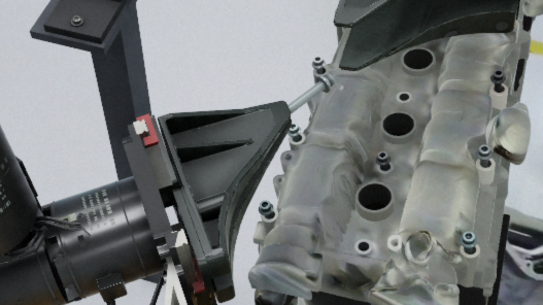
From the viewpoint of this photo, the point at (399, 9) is five hundred forty-three millimetres away.
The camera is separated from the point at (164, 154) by four hundred fifty-one millimetres.
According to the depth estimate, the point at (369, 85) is seven hundred twenty-two millimetres from the camera.
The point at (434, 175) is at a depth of six hundred forty-five millimetres.
